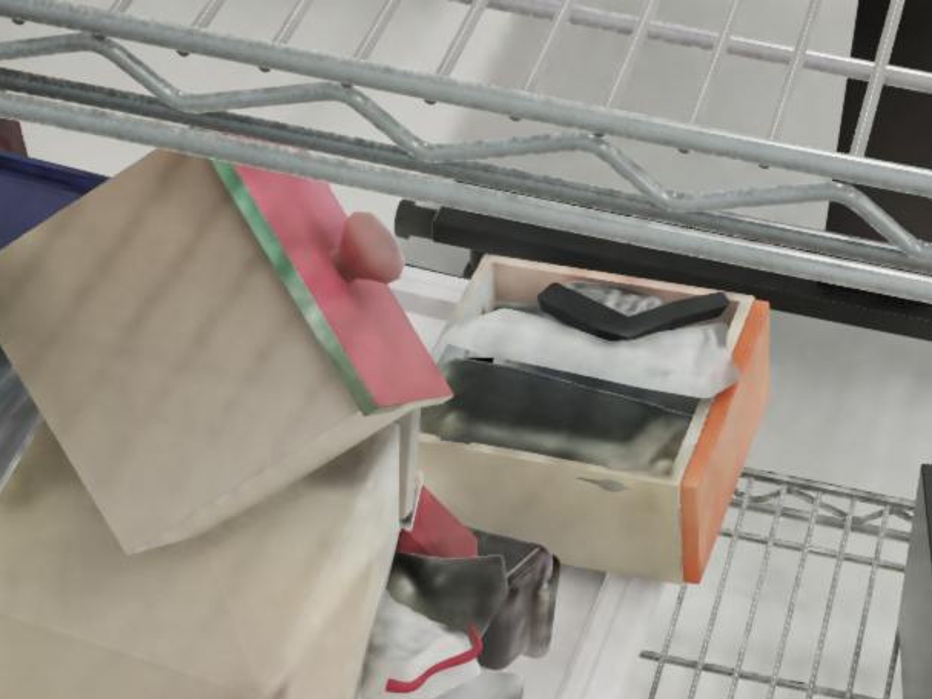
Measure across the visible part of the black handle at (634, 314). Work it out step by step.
Physical size: about 7.8 cm
Opposite edges: (540, 309), (712, 319)
Size in the image = sqrt((712 - 540)^2 + (319 - 309)^2) = 172 px
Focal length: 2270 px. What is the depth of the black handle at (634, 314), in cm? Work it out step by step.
Distance from the camera = focal length * physical size / size in the image = 2270 * 7.8 / 172 = 102.9 cm
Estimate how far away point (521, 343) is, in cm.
100.4
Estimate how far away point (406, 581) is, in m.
0.859
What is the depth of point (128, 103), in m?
0.555
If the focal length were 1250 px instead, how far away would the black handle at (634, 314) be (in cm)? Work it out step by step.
Distance from the camera = focal length * physical size / size in the image = 1250 * 7.8 / 172 = 56.7 cm
